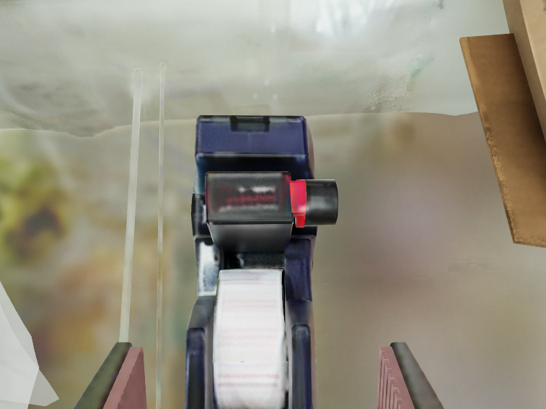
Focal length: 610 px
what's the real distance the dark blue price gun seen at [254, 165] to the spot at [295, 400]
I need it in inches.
It's about 3.7 inches.
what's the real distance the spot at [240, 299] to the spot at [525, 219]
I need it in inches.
It's about 6.0 inches.
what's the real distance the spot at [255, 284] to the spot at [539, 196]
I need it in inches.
It's about 6.2 inches.
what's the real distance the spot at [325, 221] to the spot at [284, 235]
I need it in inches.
It's about 0.7 inches.
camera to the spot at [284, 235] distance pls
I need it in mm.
212 millimeters or so.
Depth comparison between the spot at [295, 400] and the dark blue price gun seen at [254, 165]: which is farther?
The dark blue price gun seen at [254, 165] is deeper.
